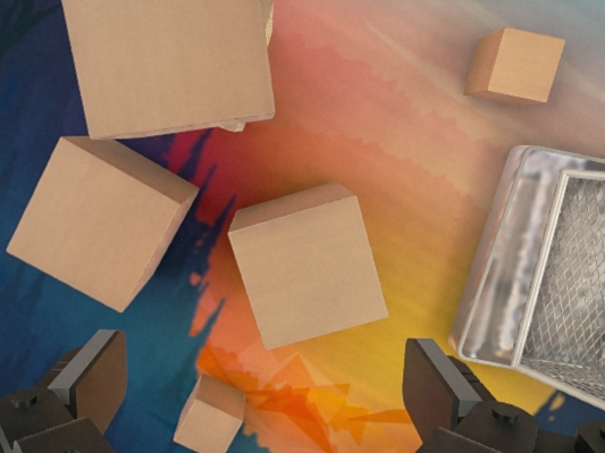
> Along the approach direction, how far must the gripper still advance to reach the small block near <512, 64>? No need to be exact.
~0.10 m
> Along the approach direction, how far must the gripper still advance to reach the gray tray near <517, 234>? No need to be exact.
~0.11 m
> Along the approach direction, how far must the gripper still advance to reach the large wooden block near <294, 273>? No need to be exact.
~0.07 m
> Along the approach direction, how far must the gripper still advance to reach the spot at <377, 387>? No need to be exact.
~0.13 m
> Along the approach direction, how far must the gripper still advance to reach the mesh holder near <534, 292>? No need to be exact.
~0.10 m
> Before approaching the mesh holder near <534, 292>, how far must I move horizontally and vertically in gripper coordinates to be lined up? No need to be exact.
0.14 m right; 0.01 m down
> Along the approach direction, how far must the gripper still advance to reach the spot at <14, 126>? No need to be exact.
~0.13 m
